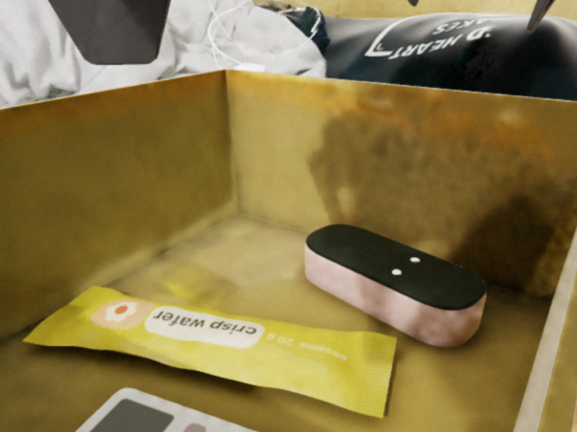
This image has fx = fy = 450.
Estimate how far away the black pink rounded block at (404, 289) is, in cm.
25.1
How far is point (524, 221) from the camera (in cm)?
25.3
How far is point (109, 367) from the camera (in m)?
0.22
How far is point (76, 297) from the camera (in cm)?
26.7
